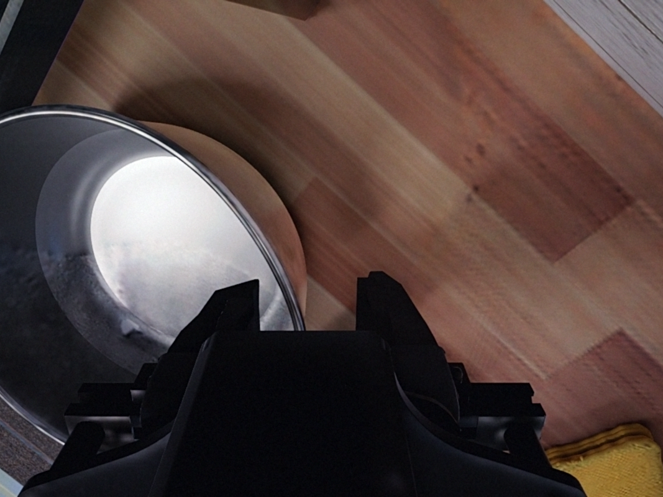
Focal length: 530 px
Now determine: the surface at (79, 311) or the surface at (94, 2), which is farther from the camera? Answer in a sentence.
The more distant is the surface at (79, 311).

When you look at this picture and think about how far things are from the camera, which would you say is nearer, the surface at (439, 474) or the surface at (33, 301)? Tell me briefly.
The surface at (439, 474), it seems.

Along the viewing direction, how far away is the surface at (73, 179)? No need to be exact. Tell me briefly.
About 18 centimeters from the camera.

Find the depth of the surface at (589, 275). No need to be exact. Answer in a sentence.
It's about 16 centimeters away.

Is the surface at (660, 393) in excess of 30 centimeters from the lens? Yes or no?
No.

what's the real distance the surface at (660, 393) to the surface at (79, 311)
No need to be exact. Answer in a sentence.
They're about 21 centimeters apart.

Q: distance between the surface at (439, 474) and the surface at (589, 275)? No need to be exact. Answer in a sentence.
It's about 10 centimeters.

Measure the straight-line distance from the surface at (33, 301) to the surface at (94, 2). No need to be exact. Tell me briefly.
Around 10 centimeters, point to point.

